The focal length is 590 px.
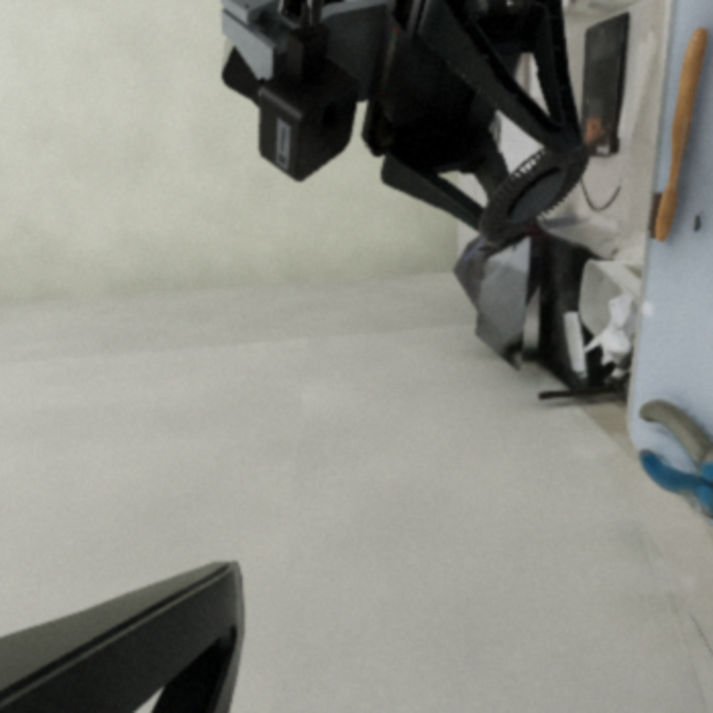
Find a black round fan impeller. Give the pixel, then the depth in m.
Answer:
(540, 196), 0.264 m

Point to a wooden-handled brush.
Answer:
(661, 212)

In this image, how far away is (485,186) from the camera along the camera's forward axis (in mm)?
320

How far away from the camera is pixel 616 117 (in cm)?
92.3

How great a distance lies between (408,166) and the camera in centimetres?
30.6

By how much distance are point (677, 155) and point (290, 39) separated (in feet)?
0.78

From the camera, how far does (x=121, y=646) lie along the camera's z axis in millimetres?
63

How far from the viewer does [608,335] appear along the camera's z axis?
800mm

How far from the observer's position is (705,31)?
0.31m

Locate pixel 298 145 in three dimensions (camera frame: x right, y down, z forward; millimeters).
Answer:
(-22, -91, 265)

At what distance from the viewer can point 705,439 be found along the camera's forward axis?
32.8cm

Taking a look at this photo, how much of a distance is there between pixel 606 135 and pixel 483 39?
844 millimetres

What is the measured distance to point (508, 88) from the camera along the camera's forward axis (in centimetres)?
24.5

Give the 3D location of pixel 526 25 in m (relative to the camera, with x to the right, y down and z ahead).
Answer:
(0.078, -0.146, 0.259)
